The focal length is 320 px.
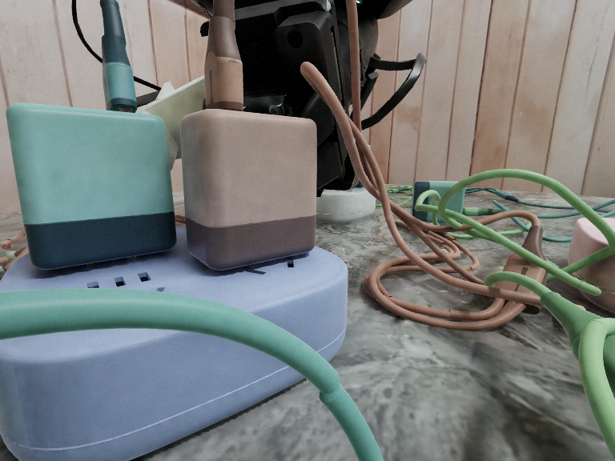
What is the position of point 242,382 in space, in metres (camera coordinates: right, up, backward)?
(-0.016, -0.037, -0.076)

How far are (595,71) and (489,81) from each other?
0.17 meters

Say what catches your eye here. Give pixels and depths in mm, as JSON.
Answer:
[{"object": "teal plug", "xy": [104, 171], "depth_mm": 93}, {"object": "orange charging cable", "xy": [524, 301], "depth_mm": 112}, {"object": "salmon pink plug", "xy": [252, 172], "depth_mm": 92}]

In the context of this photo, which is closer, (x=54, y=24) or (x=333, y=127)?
(x=333, y=127)

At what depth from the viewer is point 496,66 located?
2.224 feet

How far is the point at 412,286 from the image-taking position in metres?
0.16

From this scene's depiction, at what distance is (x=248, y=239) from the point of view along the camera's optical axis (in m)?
0.10

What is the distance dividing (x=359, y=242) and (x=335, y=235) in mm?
26

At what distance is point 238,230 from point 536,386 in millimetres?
98

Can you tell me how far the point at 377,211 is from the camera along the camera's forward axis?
38.1cm

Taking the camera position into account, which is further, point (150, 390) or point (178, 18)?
point (178, 18)

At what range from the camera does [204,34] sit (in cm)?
15.2

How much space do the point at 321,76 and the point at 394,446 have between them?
0.10 m

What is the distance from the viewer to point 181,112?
18.7 cm

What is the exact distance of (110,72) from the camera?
9.8 cm

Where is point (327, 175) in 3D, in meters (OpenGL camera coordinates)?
(0.010, 0.027, -0.157)

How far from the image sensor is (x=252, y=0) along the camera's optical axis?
7.63 inches

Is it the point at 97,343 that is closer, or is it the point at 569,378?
the point at 97,343
